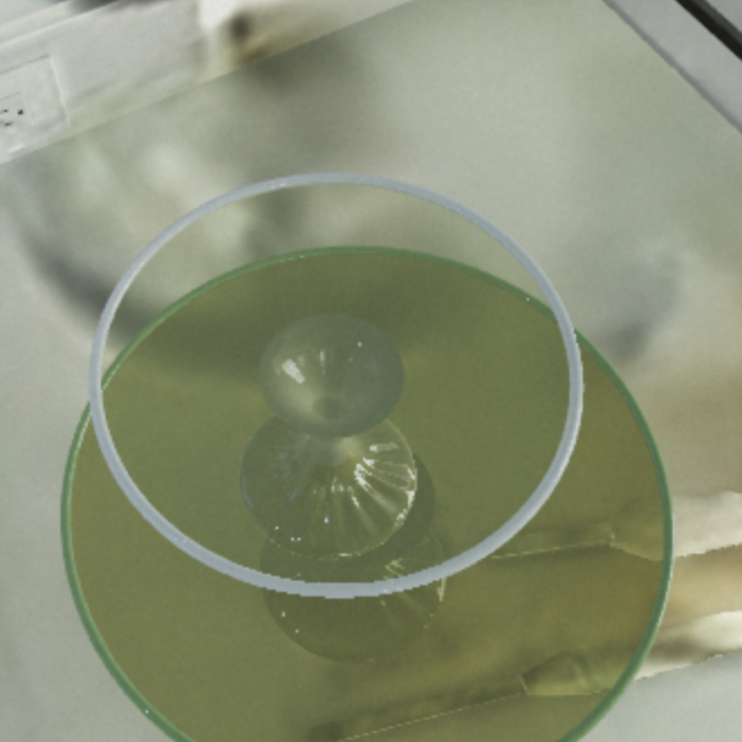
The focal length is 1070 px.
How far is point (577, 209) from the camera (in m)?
0.753
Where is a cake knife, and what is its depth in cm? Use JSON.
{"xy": [669, 655], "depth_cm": 58.9}
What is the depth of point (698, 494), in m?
0.637
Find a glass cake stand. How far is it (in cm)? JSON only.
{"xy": [348, 355], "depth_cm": 43.9}
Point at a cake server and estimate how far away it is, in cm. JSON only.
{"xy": [716, 521], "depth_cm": 62.8}
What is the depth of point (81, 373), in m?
0.706
